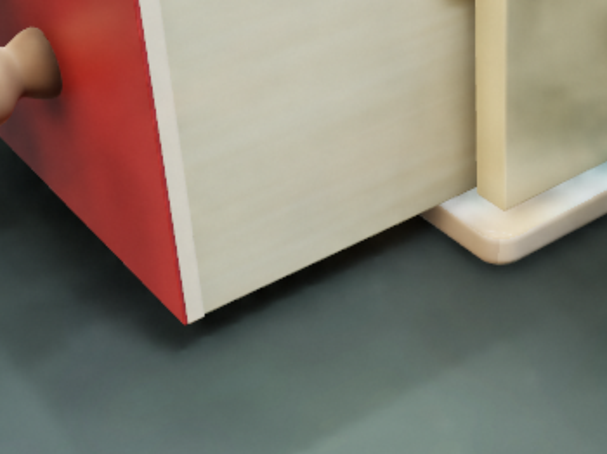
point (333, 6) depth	28.1 cm
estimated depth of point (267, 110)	28.4 cm
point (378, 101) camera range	30.2 cm
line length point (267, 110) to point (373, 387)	6.8 cm
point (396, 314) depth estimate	31.5 cm
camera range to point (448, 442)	27.7 cm
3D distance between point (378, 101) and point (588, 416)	8.8 cm
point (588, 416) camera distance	28.0 cm
